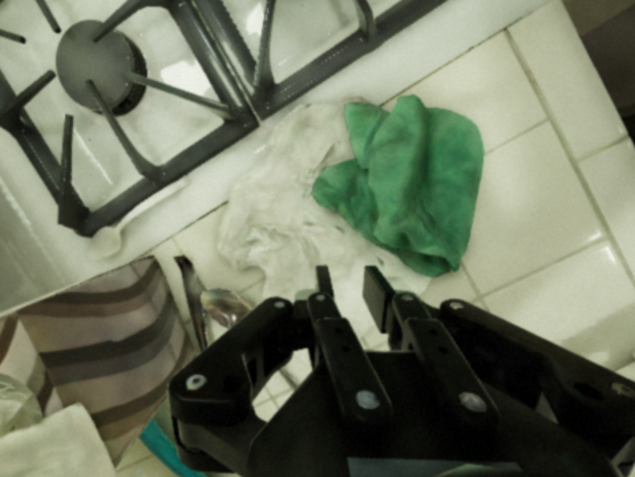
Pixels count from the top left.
From where the picture was taken, the green cloth at (387, 185) is about 20.3 cm away.
Looking through the camera, the white spoon at (108, 247) is about 26.8 cm away.
The distance between the lens and the surface at (513, 68) is 23.8 cm.
The photo places the surface at (356, 396) at a depth of 7.2 cm.
The distance from the camera to the surface at (493, 326) is 11.2 cm.
In this photo, of the surface at (72, 241) and the surface at (323, 451), the one closer to the camera is the surface at (323, 451).
Straight-line distance, the surface at (513, 68) to the white spoon at (108, 247): 40.7 cm.
